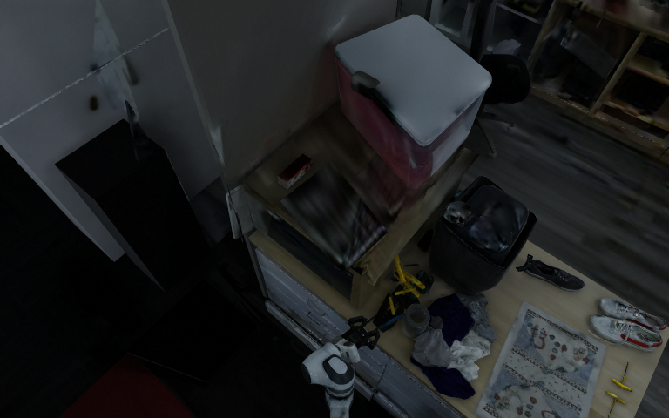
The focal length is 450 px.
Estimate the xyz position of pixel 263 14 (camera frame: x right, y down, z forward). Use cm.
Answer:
(-22.6, -62.1, 142.7)

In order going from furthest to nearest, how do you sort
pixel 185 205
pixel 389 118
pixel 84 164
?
pixel 185 205, pixel 84 164, pixel 389 118

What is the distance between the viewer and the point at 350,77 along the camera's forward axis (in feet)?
5.736

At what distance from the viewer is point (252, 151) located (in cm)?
178.7

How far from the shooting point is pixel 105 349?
8.495ft

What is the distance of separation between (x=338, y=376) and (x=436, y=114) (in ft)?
3.103

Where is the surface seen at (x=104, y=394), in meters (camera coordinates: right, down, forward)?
(-1.262, 1.018, 2.450)

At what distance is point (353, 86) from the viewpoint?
5.560 feet

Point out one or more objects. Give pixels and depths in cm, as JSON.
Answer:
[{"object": "lidded storage bin", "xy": [439, 102], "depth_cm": 160.4}, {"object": "drawer", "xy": [276, 281], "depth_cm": 216.4}, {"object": "box", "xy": [375, 179], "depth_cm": 178.6}, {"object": "printed cloth towel", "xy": [535, 348], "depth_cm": 174.2}, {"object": "dark grey rectangle", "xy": [326, 225], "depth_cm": 165.8}]

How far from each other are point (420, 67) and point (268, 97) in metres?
0.588

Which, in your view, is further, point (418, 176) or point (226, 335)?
point (226, 335)

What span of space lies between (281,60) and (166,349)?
178.0 cm

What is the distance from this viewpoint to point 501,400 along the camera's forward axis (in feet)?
5.367

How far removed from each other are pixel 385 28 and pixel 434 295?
1.123m

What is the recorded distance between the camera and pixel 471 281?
5.698 ft

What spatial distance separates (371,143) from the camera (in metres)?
1.862

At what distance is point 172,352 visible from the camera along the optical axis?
252.1 cm

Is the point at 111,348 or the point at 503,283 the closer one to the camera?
the point at 503,283
